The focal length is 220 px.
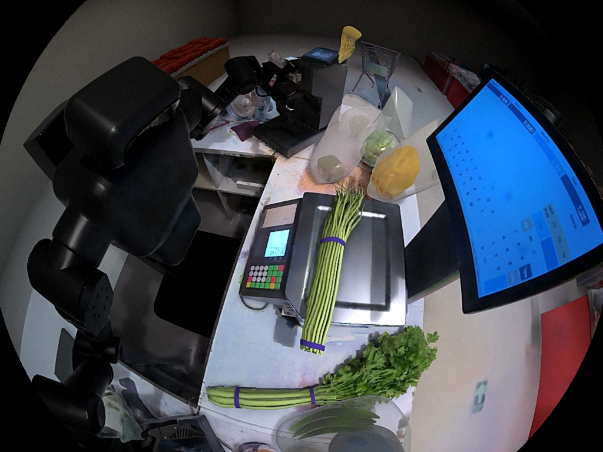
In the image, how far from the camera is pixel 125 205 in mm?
240

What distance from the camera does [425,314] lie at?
1.266m

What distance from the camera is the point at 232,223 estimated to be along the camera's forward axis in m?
1.593

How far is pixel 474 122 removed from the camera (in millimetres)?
270

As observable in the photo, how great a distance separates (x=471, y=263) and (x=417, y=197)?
180.9cm

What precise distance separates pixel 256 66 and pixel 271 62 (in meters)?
0.050

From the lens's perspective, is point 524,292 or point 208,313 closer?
point 524,292

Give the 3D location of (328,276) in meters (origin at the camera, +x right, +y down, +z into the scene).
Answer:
(0.057, 0.107, 0.445)

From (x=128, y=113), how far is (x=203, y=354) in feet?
4.588

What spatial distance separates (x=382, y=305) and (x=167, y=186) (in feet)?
1.707

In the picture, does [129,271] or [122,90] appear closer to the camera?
[122,90]

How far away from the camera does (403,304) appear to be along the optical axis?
0.451 meters

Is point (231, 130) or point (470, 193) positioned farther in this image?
point (231, 130)

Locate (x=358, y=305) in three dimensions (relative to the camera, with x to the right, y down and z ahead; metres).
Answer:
(0.132, 0.183, 0.459)

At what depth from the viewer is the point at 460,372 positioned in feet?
3.313

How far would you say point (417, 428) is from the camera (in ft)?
2.724

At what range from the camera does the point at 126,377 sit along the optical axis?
420 millimetres
